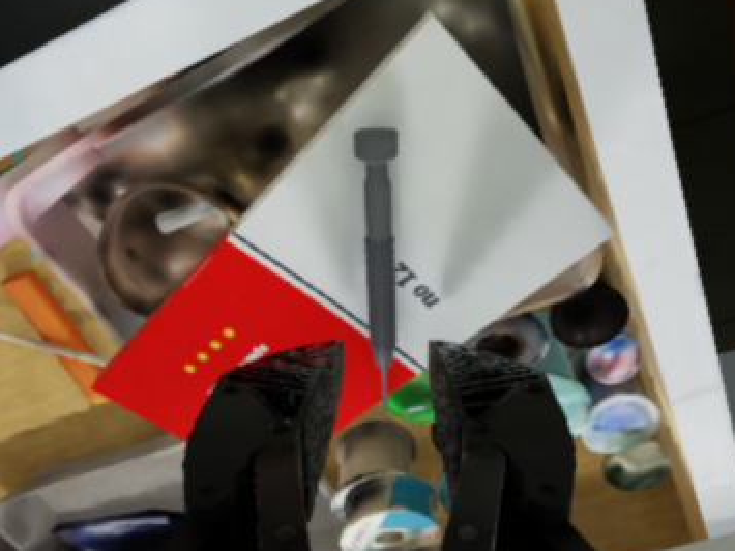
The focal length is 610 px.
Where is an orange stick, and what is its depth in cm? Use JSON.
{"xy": [52, 326], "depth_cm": 27.2}
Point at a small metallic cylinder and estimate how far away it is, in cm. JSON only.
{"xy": [369, 456], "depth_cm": 30.2}
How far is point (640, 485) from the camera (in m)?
0.285
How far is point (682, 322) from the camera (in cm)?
20.6
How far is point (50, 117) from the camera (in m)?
0.135
